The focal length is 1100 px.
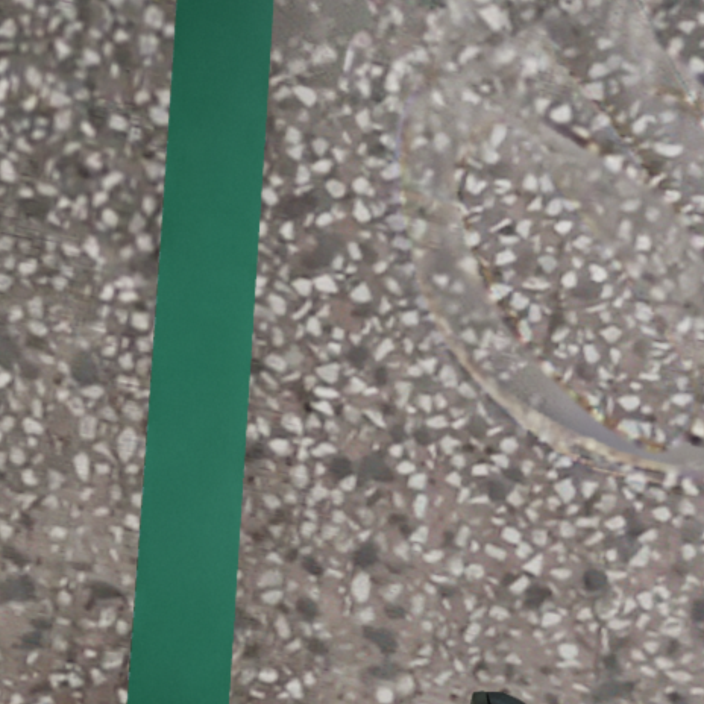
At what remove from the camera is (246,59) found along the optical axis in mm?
177

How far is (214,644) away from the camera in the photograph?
171 mm

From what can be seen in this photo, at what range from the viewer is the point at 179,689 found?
16.8cm

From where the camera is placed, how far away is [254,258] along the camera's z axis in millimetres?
177

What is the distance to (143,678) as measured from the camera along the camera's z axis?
0.167 meters

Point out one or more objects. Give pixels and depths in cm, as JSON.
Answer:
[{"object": "green strip", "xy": [211, 41], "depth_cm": 17.6}]

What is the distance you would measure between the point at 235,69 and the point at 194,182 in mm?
20

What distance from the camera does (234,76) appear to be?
17.7 cm

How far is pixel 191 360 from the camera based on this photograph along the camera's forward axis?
0.568 ft

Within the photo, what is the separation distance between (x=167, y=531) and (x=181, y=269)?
41 mm

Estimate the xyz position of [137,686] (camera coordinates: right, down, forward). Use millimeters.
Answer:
(-33, 51, 166)

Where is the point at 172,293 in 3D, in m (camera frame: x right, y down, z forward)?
(-0.029, -0.009, 0.173)

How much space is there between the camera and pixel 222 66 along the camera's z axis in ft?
0.578

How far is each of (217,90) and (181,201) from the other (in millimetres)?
19
